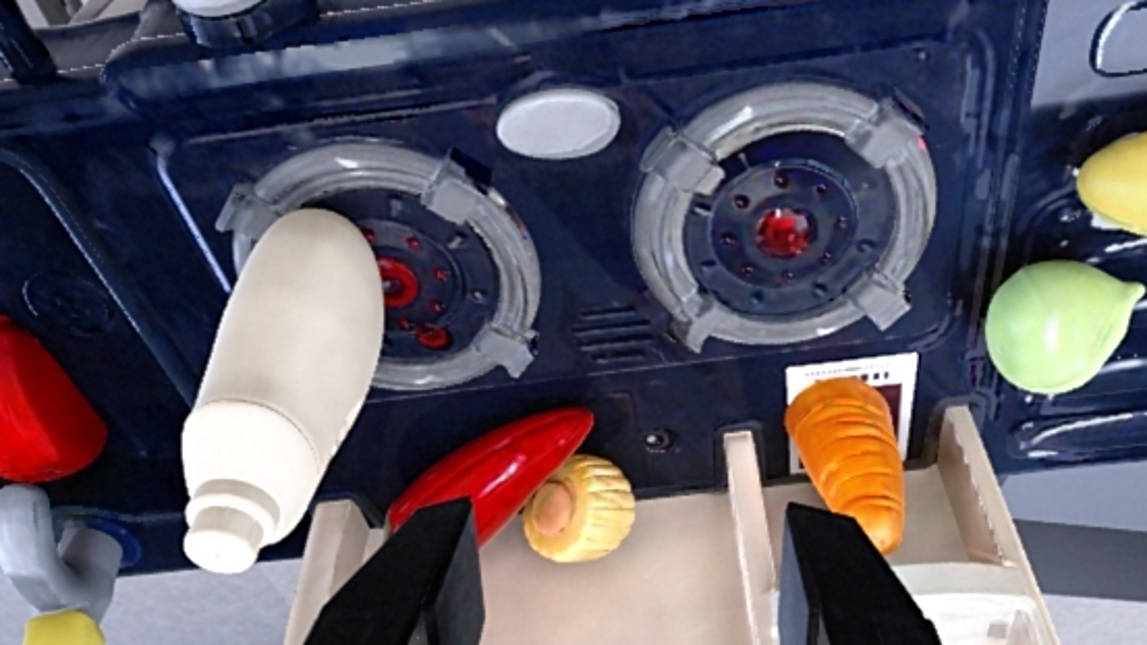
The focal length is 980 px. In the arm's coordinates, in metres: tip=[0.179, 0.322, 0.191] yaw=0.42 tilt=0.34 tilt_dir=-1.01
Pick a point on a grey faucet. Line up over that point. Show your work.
Grey faucet: at (77, 598)
Where the gripper would land: (616, 161)
Offset right in the image: about -0.183 m
Offset up in the image: about -0.134 m
Image right, in the arm's axes = (cos(yaw), sin(yaw)) = (cos(0.42), sin(0.42)) = (0.913, 0.408)
Image up, in the arm's axes = (-sin(yaw), cos(yaw)) = (-0.408, 0.913)
Move = offset right * image right + offset up * image up = -0.183 * (0.913, 0.408) + (-0.134) * (-0.408, 0.913) = (-0.112, -0.197) m
New position = tip + move = (0.179, 0.322) + (-0.112, -0.197) = (0.067, 0.125) m
Distance to move = sqrt((-0.112)^2 + (-0.197)^2) = 0.227 m
Lined up already (within 0.02 m)? 0.227 >= 0.02, so no
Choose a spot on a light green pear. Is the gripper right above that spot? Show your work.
Light green pear: at (1054, 349)
Where the gripper would land: (616, 161)
Offset right in the image: about 0.114 m
Offset up in the image: about -0.037 m
Image right, in the arm's axes = (cos(yaw), sin(yaw)) = (cos(0.42), sin(0.42)) = (0.913, 0.408)
Image up, in the arm's axes = (-sin(yaw), cos(yaw)) = (-0.408, 0.913)
Move = offset right * image right + offset up * image up = 0.114 * (0.913, 0.408) + (-0.037) * (-0.408, 0.913) = (0.119, 0.013) m
New position = tip + move = (0.179, 0.322) + (0.119, 0.013) = (0.298, 0.335) m
Distance to move = sqrt(0.119^2 + 0.013^2) = 0.120 m
Lined up (within 0.02 m)? 0.120 >= 0.02, so no
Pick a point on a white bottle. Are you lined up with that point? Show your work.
White bottle: at (278, 359)
Where the gripper would land: (616, 161)
Offset right in the image: about -0.072 m
Offset up in the image: about -0.005 m
Image right, in the arm's axes = (cos(yaw), sin(yaw)) = (cos(0.42), sin(0.42)) = (0.913, 0.408)
Image up, in the arm's axes = (-sin(yaw), cos(yaw)) = (-0.408, 0.913)
Move = offset right * image right + offset up * image up = -0.072 * (0.913, 0.408) + (-0.005) * (-0.408, 0.913) = (-0.064, -0.034) m
New position = tip + move = (0.179, 0.322) + (-0.064, -0.034) = (0.115, 0.288) m
Distance to move = sqrt((-0.064)^2 + (-0.034)^2) = 0.072 m
Lined up (within 0.02 m)? 0.072 >= 0.02, so no
